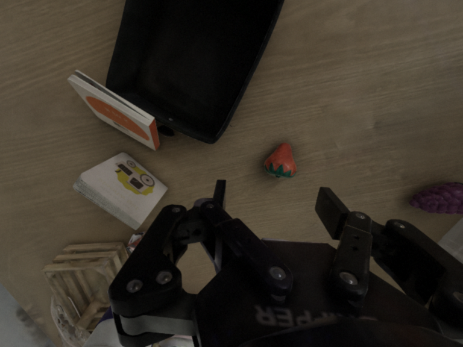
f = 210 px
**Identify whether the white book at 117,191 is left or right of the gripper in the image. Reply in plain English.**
Left for the white book at 117,191.

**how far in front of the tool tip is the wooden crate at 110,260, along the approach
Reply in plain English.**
10.4cm.

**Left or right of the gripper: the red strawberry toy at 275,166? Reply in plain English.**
right

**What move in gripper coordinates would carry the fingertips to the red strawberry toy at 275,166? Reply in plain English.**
Using the gripper's own axes, the move from the fingertips to the red strawberry toy at 275,166 is 2.2cm right, 2.0cm down and 10.7cm forward.

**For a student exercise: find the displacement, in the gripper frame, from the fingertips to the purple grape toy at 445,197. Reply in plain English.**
26.2cm right, 6.4cm down and 10.9cm forward from the fingertips.

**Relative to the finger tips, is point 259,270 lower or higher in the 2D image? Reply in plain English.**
Point 259,270 is lower in the 2D image.

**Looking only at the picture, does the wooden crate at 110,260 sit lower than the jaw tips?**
Yes.

